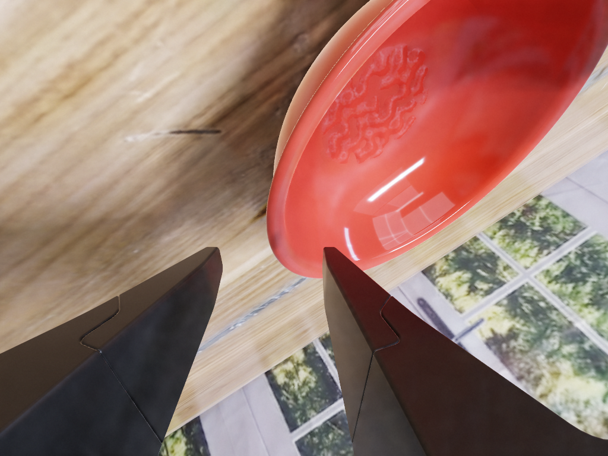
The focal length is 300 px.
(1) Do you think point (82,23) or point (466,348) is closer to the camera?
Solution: Closer: point (82,23)
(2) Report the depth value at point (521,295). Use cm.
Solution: That's 45.1 centimetres.
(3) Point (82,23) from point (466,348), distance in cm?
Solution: 53.2 centimetres or so.
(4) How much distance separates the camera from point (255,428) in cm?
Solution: It's about 52.1 centimetres away.
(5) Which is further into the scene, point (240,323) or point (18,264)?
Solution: Point (240,323) sits farther back.
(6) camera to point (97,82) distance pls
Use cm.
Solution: 10.0 centimetres.
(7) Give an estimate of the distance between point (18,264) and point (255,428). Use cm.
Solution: I get 51.0 centimetres.
